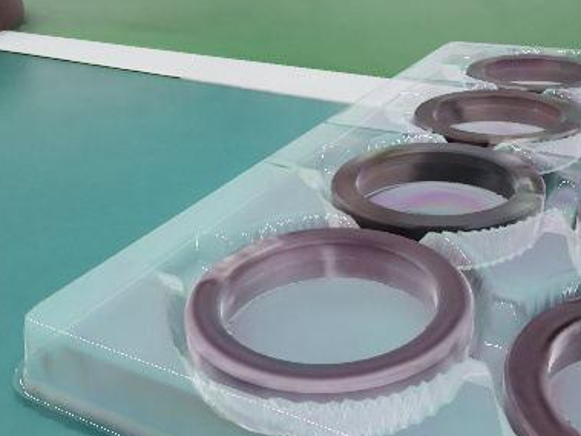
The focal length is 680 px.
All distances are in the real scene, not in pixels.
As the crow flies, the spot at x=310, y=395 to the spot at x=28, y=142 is 20 centimetres.
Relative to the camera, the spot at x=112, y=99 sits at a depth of 32 centimetres.
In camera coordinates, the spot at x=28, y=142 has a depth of 27 centimetres.
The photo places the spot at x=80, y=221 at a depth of 21 centimetres.
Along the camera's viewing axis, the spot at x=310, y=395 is 11 centimetres out.
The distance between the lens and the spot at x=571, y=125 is 21 centimetres.
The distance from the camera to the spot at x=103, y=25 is 50 centimetres.
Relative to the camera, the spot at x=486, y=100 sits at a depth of 25 centimetres.
